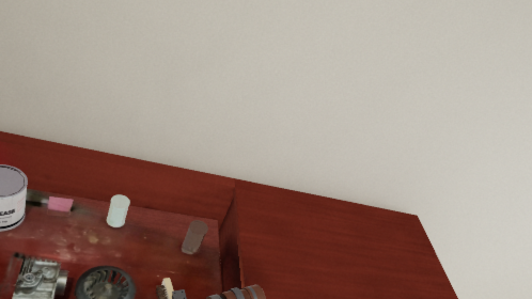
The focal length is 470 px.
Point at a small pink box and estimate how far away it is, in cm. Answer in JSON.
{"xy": [63, 207], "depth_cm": 127.6}
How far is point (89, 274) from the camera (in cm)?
112.7
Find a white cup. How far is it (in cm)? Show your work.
Location: (118, 214)
Opposite edges: (114, 227), (121, 195)
Size in pixels = sqrt((121 - 114)**2 + (227 - 195)**2) = 33 px
Actual size ~ 9.2 cm
Distance from the camera = focal length * actual size / size in pixels = 470 * 9.2 / 33 = 131.0 cm
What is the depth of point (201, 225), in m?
1.33
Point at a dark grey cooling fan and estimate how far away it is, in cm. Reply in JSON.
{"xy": [96, 290], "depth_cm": 112.5}
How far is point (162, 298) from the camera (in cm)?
109.8
